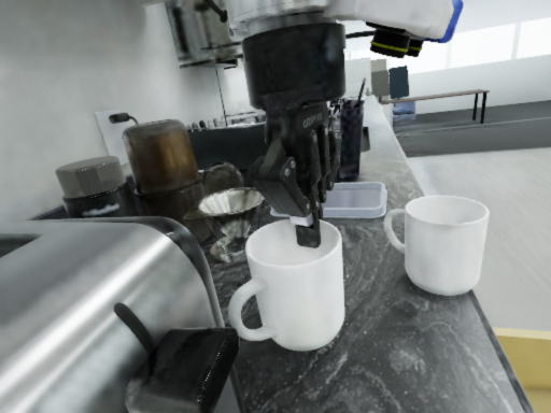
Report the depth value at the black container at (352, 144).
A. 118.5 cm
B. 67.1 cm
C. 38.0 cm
B. 67.1 cm
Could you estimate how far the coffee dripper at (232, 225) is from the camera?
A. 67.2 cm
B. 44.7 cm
B. 44.7 cm
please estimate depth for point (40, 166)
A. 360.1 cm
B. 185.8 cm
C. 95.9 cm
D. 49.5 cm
D. 49.5 cm
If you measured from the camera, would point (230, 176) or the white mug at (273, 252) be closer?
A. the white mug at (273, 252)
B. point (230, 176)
A. the white mug at (273, 252)
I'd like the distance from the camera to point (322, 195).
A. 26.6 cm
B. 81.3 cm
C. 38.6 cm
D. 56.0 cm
A. 26.6 cm
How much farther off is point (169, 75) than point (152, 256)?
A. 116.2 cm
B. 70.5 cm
B. 70.5 cm
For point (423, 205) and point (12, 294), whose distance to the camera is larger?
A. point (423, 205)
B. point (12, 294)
A. point (423, 205)
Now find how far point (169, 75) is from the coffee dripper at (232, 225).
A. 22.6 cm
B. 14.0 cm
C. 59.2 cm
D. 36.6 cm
C. 59.2 cm
